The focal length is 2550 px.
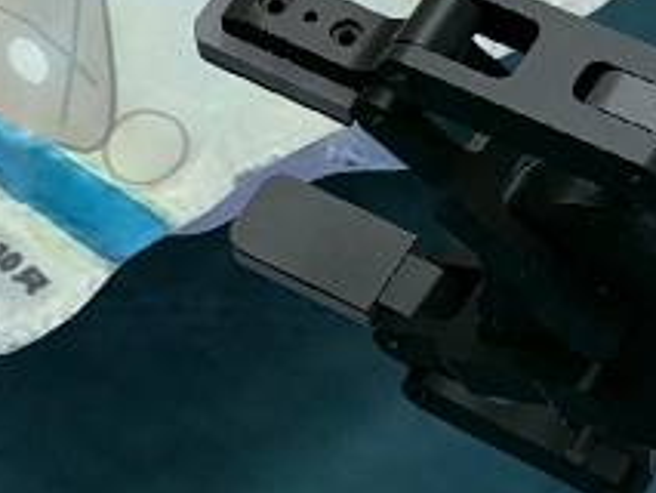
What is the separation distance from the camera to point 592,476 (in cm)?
55.3

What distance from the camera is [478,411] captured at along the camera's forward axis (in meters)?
0.560

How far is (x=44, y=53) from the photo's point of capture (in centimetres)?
61.0

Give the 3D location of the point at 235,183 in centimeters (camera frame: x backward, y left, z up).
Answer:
(-61.0, 2.2, 1.5)

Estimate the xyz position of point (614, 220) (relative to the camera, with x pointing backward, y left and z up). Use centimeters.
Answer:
(-47.3, -5.3, 0.5)

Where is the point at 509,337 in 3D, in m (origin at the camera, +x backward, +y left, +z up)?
(-0.525, -0.037, -0.019)

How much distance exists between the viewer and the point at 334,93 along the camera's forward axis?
0.489 m

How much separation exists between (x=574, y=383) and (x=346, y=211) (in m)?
0.081

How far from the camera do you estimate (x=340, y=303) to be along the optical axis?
0.556 metres

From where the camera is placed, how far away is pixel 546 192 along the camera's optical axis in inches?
19.32

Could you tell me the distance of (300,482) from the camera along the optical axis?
67.1 centimetres

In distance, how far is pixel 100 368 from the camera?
2.246 ft

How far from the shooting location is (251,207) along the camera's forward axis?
1.862 ft
